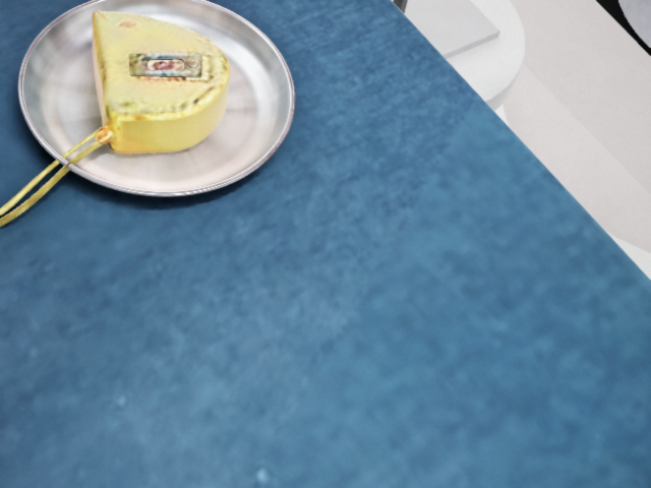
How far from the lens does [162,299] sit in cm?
58.9

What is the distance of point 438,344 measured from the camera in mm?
596

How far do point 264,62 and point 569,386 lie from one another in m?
0.235

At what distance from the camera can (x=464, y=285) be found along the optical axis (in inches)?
24.36

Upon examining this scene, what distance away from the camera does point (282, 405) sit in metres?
0.565

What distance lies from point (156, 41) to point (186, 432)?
0.204 meters

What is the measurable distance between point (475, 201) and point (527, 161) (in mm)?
43

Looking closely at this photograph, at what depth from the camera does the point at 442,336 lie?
1.966 feet

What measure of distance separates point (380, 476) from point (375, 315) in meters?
0.083

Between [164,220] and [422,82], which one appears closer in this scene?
[164,220]

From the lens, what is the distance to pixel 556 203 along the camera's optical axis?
0.658 m

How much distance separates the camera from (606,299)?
62.6 centimetres

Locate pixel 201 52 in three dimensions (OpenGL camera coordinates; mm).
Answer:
(-62, 96, -637)

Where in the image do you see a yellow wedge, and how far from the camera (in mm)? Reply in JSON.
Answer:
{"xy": [149, 101], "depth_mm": 613}

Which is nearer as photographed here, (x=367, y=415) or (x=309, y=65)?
(x=367, y=415)

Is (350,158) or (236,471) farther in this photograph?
(350,158)

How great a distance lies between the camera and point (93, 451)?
1.766ft

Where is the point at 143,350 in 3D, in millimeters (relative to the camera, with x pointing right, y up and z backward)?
(-81, -48, -571)
